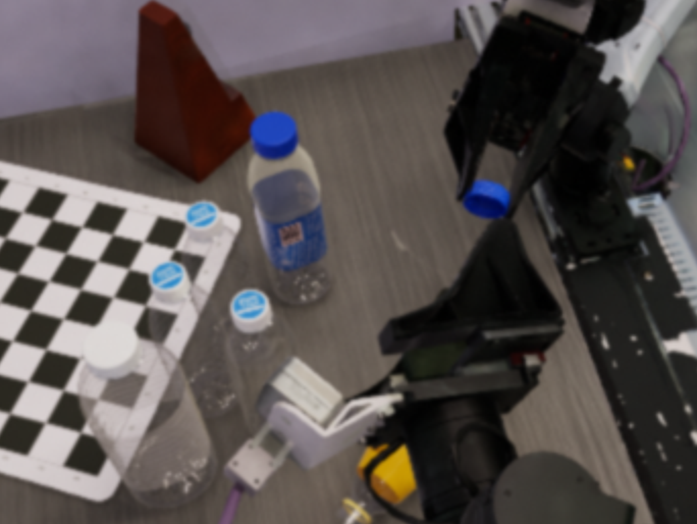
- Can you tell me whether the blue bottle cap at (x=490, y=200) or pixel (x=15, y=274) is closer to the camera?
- The blue bottle cap at (x=490, y=200).
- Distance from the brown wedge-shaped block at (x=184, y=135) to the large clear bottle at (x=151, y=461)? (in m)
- 0.396 m.
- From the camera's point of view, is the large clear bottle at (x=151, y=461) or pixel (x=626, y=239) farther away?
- Pixel (x=626, y=239).
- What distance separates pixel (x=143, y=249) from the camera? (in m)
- 1.068 m.
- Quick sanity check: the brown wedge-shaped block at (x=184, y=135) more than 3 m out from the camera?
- No.
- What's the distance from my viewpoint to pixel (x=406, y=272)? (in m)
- 1.032 m.
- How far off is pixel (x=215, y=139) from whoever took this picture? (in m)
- 1.108 m.
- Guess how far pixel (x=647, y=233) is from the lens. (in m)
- 1.030 m.
